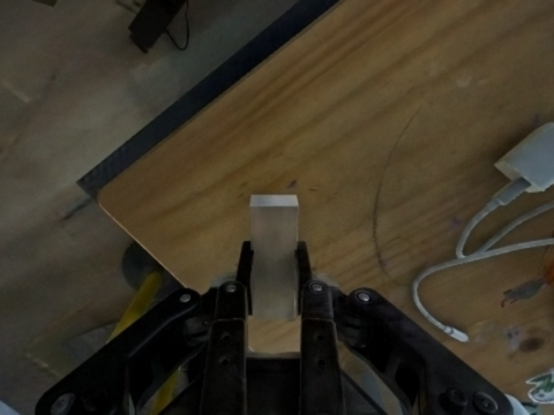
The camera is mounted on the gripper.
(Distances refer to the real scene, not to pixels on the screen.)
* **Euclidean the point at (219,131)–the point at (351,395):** 147 millimeters
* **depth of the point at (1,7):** 916 millimeters
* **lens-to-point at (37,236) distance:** 1261 millimeters
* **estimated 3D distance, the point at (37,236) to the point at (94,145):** 523 millimeters
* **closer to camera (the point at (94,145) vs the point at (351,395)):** the point at (351,395)
